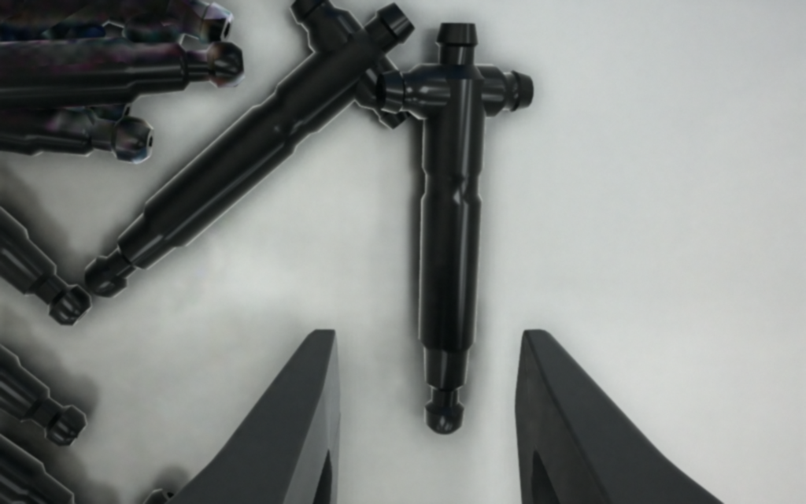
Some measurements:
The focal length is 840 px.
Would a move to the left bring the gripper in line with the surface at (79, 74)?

Yes.

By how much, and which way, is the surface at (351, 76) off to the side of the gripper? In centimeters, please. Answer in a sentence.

The left-right offset of the surface at (351, 76) with respect to the end effector is 1.0 cm to the left.

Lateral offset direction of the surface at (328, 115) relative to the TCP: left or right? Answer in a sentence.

Horizontally, the surface at (328, 115) is offset from the gripper to the left.

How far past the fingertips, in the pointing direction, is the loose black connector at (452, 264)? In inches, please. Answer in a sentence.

The gripper's remaining advance to be level with the loose black connector at (452, 264) is 0.4 in.

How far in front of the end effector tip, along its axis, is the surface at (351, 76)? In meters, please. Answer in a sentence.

The remaining forward travel before the fingers are even with the surface at (351, 76) is 0.023 m.

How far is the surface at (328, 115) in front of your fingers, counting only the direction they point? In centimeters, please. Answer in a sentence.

Only counting the approach direction, the surface at (328, 115) is forward of the fingertip plane by 2.2 cm.

